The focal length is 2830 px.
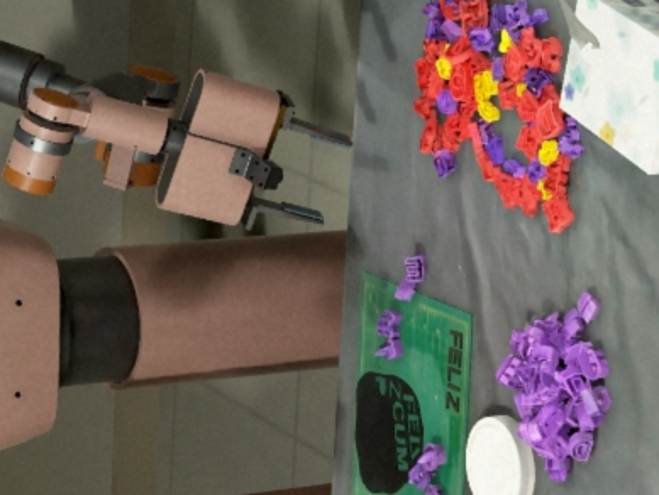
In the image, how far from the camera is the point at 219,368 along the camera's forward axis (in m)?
3.517

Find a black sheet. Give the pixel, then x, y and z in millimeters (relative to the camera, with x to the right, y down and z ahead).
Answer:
[378,406], at (53, 170, 3032)

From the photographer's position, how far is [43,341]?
3344mm

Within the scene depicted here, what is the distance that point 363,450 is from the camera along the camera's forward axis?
3.067m

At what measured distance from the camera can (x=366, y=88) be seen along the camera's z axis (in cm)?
301.7

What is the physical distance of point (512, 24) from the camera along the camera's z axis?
274.3 centimetres

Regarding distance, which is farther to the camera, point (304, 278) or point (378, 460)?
point (304, 278)

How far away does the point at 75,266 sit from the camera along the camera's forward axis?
343.7cm

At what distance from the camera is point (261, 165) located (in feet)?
9.269

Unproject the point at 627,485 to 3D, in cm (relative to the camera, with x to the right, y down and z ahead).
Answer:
(27.9, 22.3, 264.9)

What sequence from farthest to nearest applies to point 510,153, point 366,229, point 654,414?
1. point 366,229
2. point 510,153
3. point 654,414

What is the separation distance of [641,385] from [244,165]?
48.2 centimetres

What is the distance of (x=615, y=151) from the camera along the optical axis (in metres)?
2.630

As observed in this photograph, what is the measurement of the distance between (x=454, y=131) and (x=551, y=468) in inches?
14.63

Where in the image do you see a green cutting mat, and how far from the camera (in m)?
(420, 368), 2.954 m

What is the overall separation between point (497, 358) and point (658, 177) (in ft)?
1.102

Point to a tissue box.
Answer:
[653,95]

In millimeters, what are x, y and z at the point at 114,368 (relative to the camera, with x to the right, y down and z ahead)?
(-262, 147, 3447)

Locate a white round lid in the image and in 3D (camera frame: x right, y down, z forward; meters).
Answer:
(500, 485), at (0.170, 0.236, 2.807)

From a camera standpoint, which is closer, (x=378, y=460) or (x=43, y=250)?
(x=378, y=460)

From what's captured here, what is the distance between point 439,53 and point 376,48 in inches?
5.38
